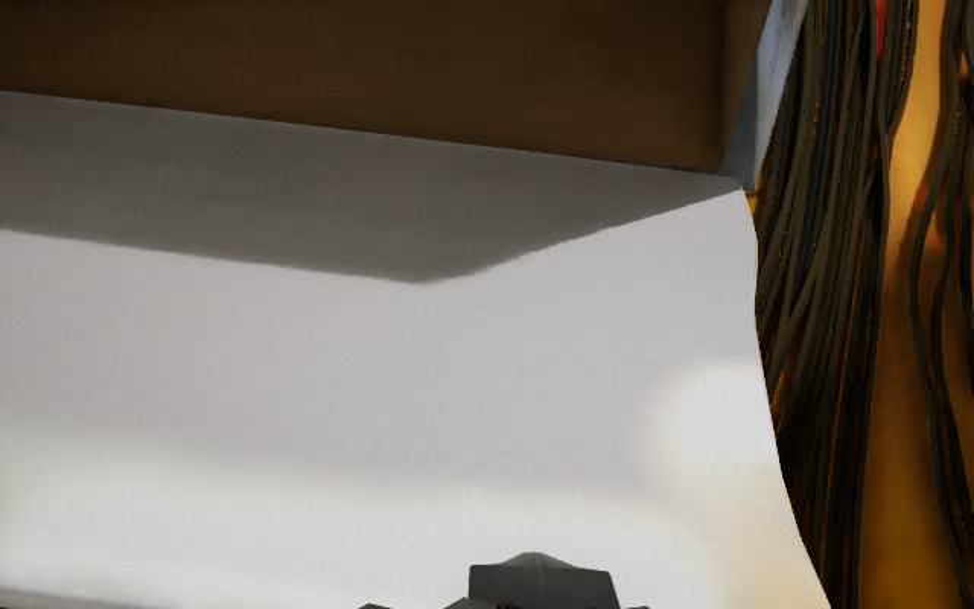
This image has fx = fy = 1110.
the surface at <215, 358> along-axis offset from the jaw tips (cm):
5.9
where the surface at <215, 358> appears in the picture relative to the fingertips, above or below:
above
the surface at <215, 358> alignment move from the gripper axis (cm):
left: 8.0; up: 3.6
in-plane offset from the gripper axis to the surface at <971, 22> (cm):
right: 18.7; up: 15.5
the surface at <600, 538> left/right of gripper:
right
